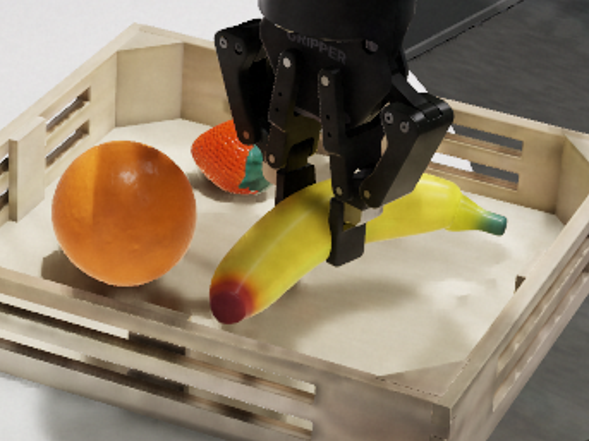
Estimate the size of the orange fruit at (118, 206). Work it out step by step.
Physical span ≈ 7.3 cm
Edge pixels: (73, 161), (176, 264)
Apparent span = √((176 - 73)² + (264 - 161)²) = 146 px
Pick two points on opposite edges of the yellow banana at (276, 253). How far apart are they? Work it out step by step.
Physical span ≈ 3.5 cm
Edge pixels: (253, 224), (298, 280)
Apparent span = √((298 - 253)² + (280 - 224)²) = 72 px
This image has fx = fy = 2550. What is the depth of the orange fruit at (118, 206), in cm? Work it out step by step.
Distance from the camera = focal length × physical span / apparent span = 2550 × 7.3 / 146 = 127.5 cm
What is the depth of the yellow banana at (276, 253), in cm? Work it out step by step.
Distance from the camera = focal length × physical span / apparent span = 2550 × 3.5 / 72 = 124.0 cm
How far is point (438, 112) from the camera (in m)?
1.187
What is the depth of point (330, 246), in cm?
124.5
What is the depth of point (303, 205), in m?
1.240
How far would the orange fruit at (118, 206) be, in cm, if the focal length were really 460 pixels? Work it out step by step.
Distance from the camera = focal length × physical span / apparent span = 460 × 7.3 / 146 = 23.0 cm
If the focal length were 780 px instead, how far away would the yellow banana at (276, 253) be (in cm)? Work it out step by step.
Distance from the camera = focal length × physical span / apparent span = 780 × 3.5 / 72 = 37.9 cm
